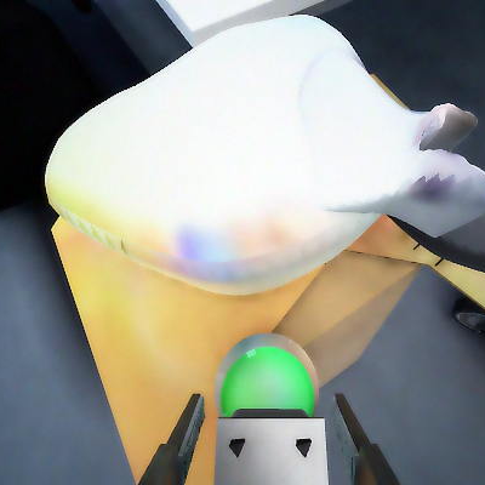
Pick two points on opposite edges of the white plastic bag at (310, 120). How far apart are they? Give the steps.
True size ~ 16.7 cm
Endpoints: (307, 15), (315, 269)
Size in the image = sqrt((315 - 307)**2 + (269 - 15)**2) = 254 px
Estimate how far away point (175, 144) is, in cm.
16.0
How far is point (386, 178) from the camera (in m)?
0.136
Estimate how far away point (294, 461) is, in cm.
6.5
